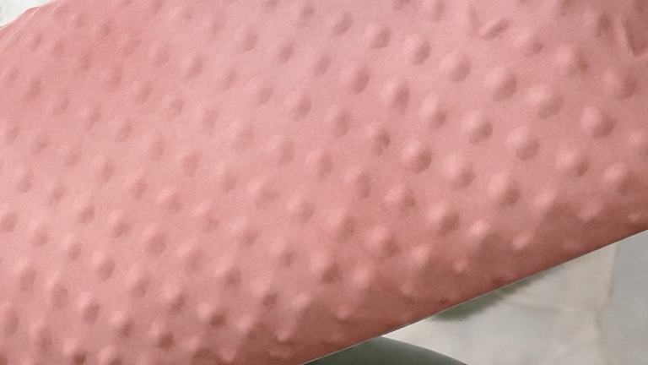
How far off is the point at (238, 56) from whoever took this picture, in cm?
Roughly 79.3 cm.
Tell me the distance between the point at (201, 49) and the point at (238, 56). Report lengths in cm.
Roughly 2.1 cm.
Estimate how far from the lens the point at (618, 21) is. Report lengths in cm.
Roughly 74.6 cm.
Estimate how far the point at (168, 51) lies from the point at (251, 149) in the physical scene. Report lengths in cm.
Roughly 7.0 cm.
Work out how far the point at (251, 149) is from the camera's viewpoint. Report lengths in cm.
Roughly 77.7 cm.
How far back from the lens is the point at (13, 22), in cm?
Roughly 89.4 cm.
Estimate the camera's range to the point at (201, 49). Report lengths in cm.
Roughly 80.3 cm.
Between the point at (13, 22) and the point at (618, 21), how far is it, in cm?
Roughly 32.4 cm.
